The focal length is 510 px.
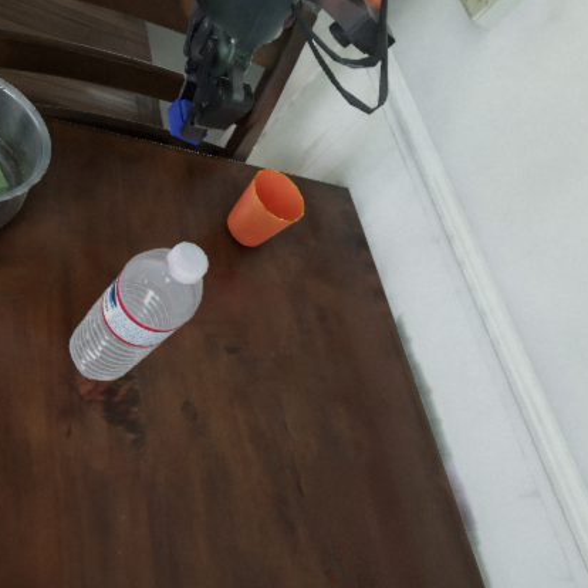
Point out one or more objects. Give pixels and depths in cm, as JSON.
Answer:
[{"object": "clear water bottle", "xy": [98, 348], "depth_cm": 42.8}, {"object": "orange cup", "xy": [271, 202], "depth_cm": 68.4}]

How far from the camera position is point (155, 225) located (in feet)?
1.969

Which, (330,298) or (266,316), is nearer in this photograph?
(266,316)

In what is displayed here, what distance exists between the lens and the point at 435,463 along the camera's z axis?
0.717 metres

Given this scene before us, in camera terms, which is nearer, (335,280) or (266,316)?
(266,316)

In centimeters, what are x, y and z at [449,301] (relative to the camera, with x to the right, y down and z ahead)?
(21.7, 0.8, 74.2)

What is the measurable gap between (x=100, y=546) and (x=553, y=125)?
2.211 ft

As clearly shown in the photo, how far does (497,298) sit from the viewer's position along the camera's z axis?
2.248 ft

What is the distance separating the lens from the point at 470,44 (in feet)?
2.433

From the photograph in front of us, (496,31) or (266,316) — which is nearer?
(266,316)

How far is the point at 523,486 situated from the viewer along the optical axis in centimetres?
65.3

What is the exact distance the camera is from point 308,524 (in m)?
0.556

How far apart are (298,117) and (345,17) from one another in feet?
2.197

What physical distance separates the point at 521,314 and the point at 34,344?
0.564m

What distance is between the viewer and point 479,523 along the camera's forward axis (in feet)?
2.278

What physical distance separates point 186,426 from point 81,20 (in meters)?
1.794

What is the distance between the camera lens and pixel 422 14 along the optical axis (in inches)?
31.87

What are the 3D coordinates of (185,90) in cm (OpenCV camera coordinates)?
(-10.4, -19.6, 47.6)
